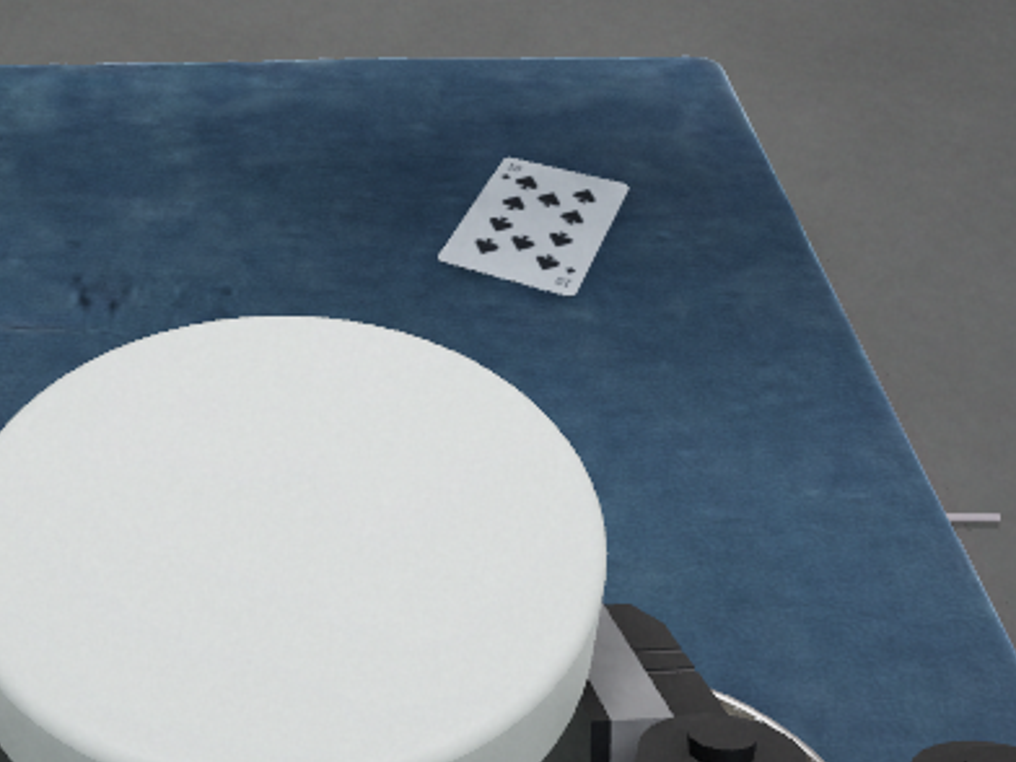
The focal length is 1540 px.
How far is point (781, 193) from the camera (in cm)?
65.6
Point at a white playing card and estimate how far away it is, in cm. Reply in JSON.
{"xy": [498, 231], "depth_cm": 62.2}
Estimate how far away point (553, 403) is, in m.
0.543
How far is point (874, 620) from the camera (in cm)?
46.6
